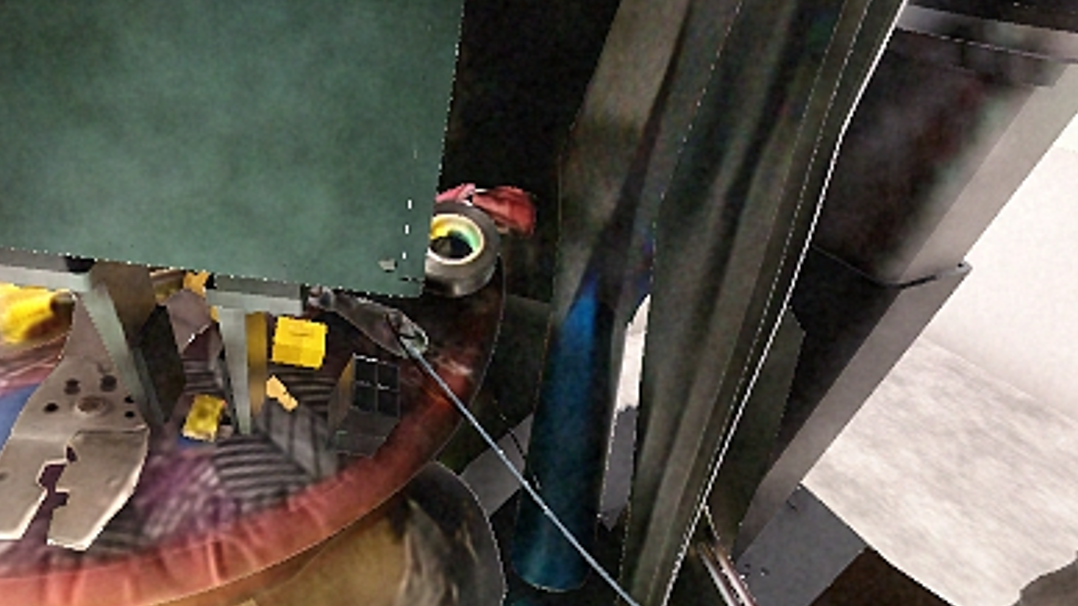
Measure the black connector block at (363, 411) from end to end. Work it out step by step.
Real span ≈ 4.2 cm
Edges: (360, 455), (368, 358)
Span in the image = √((368 - 360)² + (455 - 358)²) = 97 px
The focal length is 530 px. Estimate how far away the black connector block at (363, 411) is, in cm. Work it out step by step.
Distance from the camera = focal length · real span / span in the image = 530 · 4.2 / 97 = 22.9 cm
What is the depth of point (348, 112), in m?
0.114
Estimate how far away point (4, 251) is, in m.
0.138
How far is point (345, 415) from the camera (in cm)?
21.1
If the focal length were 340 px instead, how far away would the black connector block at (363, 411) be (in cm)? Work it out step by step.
Distance from the camera = focal length · real span / span in the image = 340 · 4.2 / 97 = 14.7 cm
